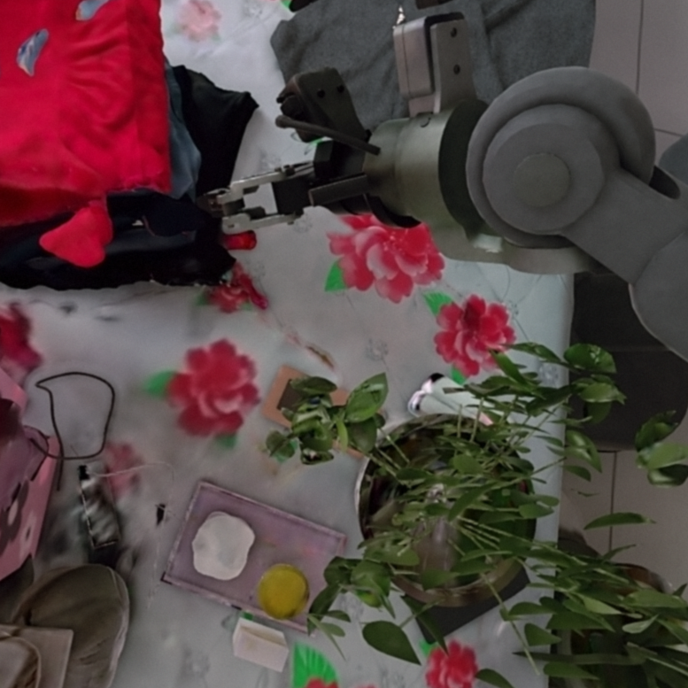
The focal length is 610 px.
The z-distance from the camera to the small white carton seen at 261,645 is 72.0 centimetres.
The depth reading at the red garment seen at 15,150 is 51.0 centimetres.
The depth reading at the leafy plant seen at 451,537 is 73.3 centimetres.
